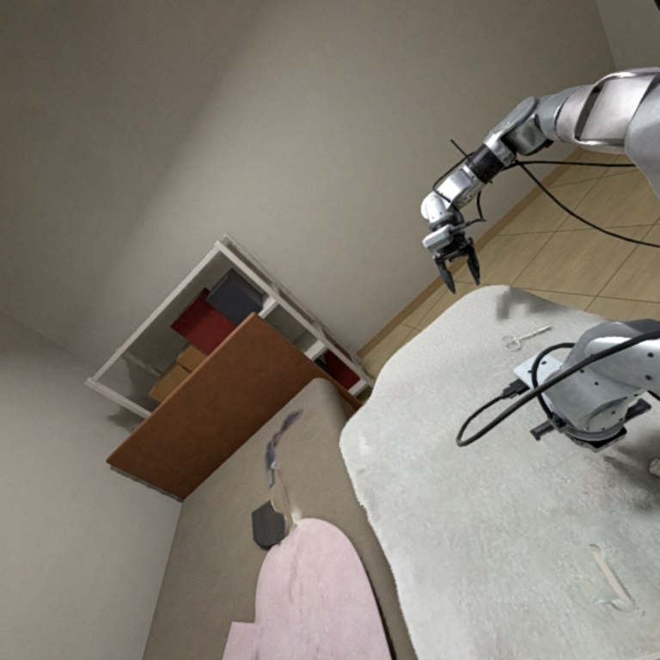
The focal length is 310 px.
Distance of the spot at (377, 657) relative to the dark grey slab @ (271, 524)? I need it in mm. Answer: 549 mm.
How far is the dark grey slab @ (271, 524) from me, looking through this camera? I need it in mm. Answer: 1079 mm.
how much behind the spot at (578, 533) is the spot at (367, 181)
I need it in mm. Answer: 1557 mm.
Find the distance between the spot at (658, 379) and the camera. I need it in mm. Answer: 225 mm.
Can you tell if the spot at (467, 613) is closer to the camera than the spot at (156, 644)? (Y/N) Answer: Y.
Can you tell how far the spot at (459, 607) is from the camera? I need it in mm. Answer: 415 mm.
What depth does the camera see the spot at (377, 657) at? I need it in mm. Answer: 618 mm.
